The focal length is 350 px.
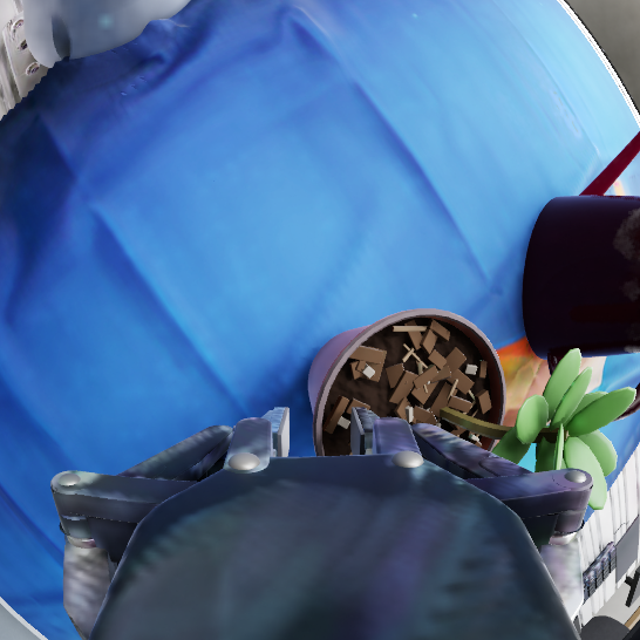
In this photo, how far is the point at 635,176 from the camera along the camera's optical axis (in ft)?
1.166

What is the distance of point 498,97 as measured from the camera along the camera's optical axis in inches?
11.43

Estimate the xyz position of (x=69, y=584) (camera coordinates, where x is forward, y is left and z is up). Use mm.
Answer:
(40, 46, -49)

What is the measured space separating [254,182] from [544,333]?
278 millimetres

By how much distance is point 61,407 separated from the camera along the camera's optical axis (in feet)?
0.705

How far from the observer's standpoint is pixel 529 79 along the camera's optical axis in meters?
0.302

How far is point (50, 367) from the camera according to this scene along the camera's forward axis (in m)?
0.214

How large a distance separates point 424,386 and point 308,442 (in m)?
0.122

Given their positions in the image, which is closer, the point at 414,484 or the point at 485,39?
the point at 414,484

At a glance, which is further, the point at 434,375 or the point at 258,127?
the point at 258,127

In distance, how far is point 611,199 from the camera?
0.226 meters

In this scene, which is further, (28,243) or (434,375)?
(28,243)

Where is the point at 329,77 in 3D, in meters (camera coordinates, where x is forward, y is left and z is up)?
(0.248, -0.009, 0.203)

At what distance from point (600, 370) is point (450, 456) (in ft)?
1.297

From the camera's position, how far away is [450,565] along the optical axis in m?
0.033

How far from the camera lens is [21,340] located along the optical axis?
0.206m

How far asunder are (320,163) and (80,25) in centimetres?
21.5
